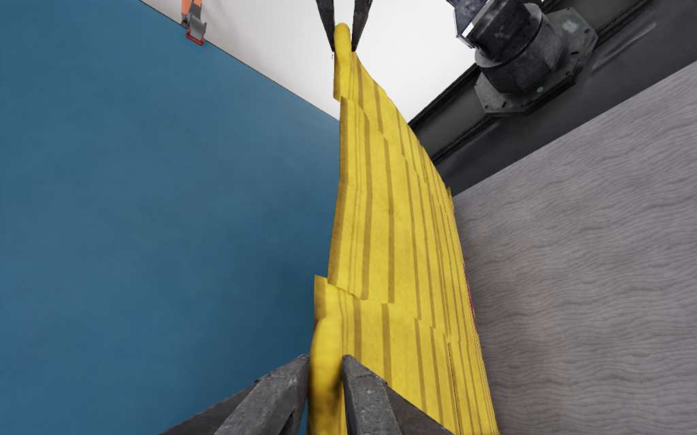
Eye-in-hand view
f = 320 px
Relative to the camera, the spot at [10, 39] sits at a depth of 44.4 cm.
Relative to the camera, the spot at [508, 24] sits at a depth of 55.9 cm.
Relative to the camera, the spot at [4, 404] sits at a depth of 28.8 cm.
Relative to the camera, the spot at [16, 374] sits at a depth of 30.1 cm.
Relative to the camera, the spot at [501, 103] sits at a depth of 63.8 cm.
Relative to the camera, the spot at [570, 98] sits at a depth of 57.3 cm.
